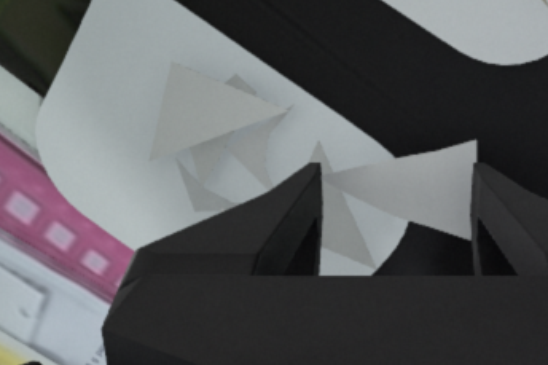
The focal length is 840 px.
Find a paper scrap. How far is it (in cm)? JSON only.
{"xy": [421, 195], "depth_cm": 19.8}
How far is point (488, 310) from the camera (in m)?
0.113
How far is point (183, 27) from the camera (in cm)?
22.5
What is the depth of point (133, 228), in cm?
26.2
